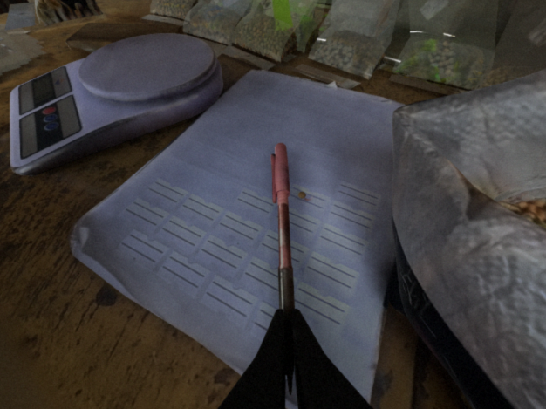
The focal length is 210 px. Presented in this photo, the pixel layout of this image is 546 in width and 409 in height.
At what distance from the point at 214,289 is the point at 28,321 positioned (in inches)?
4.48

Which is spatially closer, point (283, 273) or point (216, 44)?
point (283, 273)

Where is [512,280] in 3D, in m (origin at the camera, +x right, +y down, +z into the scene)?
(0.076, 0.024, 0.068)

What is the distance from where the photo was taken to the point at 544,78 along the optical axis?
85 mm

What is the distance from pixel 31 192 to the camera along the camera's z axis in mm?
185

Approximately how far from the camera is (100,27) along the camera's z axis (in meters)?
0.345

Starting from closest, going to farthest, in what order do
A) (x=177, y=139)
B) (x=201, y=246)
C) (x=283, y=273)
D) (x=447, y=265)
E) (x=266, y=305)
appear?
(x=447, y=265) → (x=283, y=273) → (x=266, y=305) → (x=201, y=246) → (x=177, y=139)

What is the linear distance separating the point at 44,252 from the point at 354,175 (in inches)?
9.79

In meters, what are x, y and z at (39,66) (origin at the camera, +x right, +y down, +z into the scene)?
(-0.338, -0.199, 0.310)

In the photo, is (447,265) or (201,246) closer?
(447,265)

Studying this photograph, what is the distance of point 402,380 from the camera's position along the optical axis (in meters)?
0.118

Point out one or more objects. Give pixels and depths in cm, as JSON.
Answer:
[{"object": "white digital scale", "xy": [77, 92], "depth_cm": 23.0}, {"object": "clear plastic seed bag", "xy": [361, 23], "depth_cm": 30.8}]

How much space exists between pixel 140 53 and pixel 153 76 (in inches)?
2.35

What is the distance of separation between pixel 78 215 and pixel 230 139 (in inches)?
5.62

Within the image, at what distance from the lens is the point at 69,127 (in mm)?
202

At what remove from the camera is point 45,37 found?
369 mm

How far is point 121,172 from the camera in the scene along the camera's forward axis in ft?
0.655

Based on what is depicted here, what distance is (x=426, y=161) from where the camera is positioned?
0.318ft
